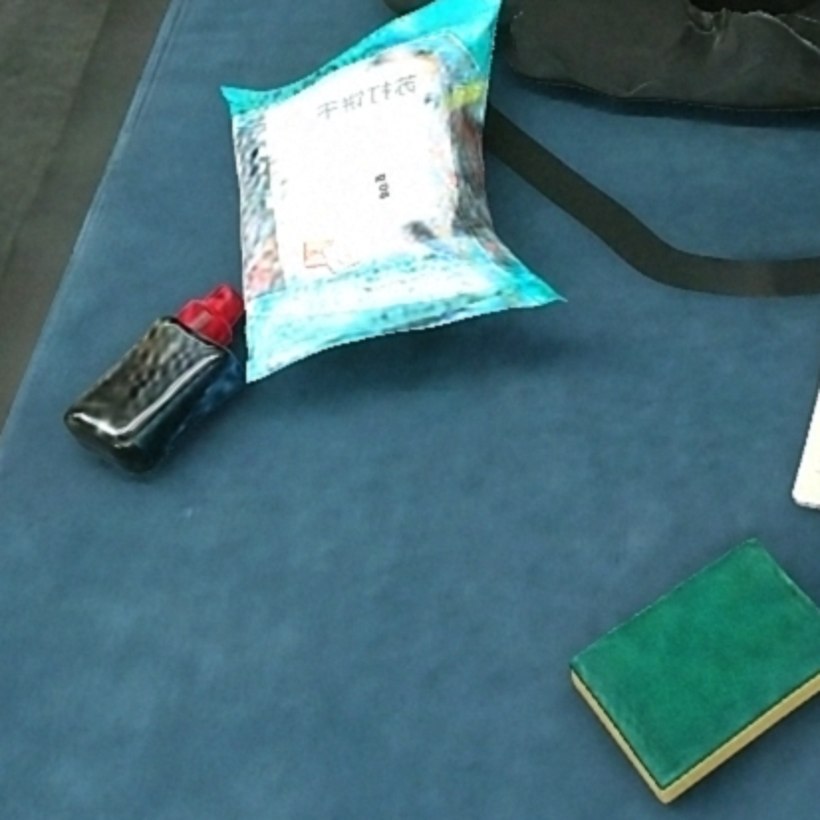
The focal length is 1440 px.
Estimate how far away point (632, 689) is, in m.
0.600
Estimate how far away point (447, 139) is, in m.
0.758
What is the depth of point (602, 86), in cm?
79.3
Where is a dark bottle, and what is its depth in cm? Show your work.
Location: (143, 378)
Endpoints: (97, 454), (212, 339)
Size in the image = sqrt((212 - 97)**2 + (454 - 339)**2) = 163 px
Real size ~ 7.9 cm
Distance from the camera = focal length * real size / size in the image = 1440 * 7.9 / 163 = 69.8 cm
